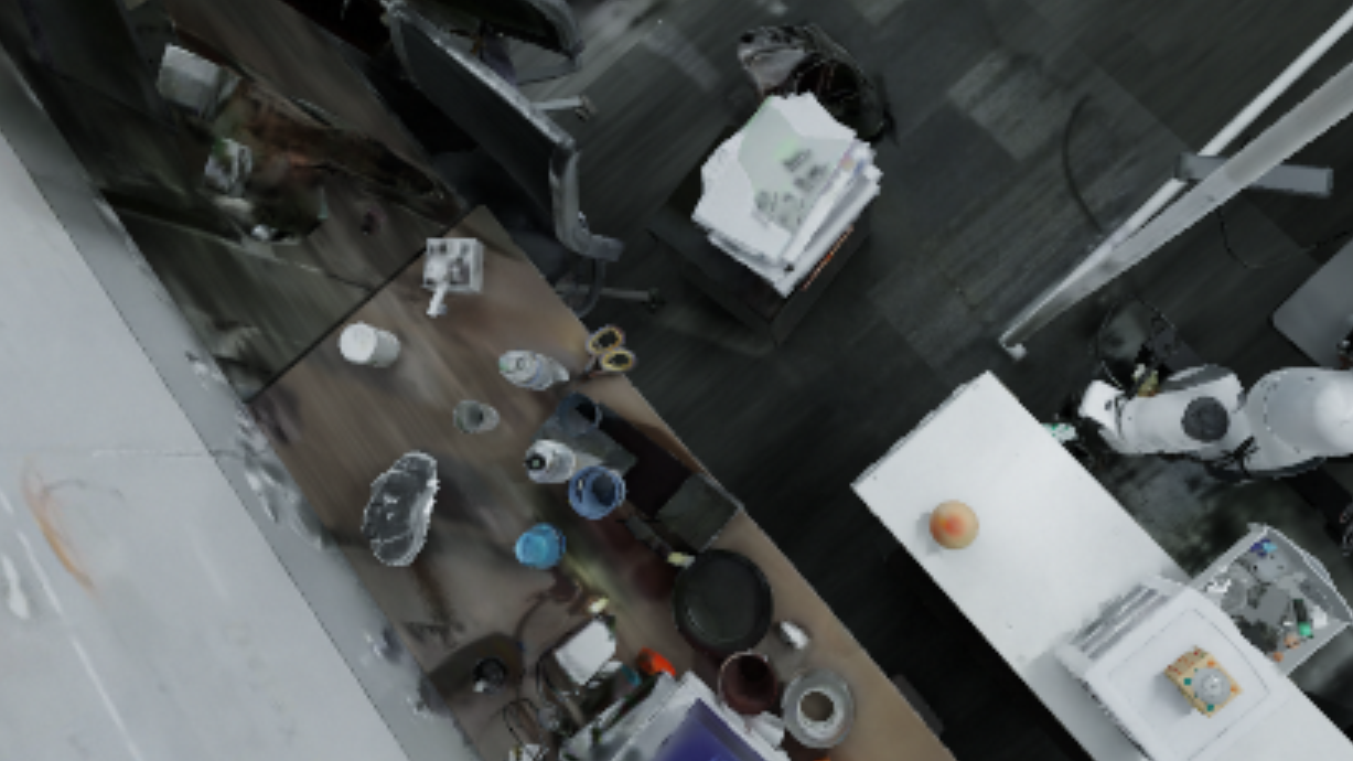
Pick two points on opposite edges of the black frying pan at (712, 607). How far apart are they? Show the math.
Actual size ~ 14.1 cm
Edge pixels: (671, 593), (745, 556)
Size in the image = sqrt((745 - 671)**2 + (593 - 556)**2) = 83 px
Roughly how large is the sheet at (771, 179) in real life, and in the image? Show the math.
Actual size ~ 31.1 cm
Edge pixels: (733, 237), (821, 106)
Size in the image = sqrt((821 - 733)**2 + (237 - 106)**2) = 158 px
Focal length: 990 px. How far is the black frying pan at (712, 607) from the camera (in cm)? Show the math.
Distance from the camera = focal length * actual size / size in the image = 990 * 14.1 / 83 = 168.2 cm
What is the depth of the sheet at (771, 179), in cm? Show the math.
Distance from the camera = focal length * actual size / size in the image = 990 * 31.1 / 158 = 194.9 cm
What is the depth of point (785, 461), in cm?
248.9
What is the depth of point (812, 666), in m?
1.67
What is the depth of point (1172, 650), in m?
1.36
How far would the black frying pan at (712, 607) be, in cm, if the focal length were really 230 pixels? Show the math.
Distance from the camera = focal length * actual size / size in the image = 230 * 14.1 / 83 = 39.1 cm
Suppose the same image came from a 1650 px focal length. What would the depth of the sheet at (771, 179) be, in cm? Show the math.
Distance from the camera = focal length * actual size / size in the image = 1650 * 31.1 / 158 = 324.8 cm
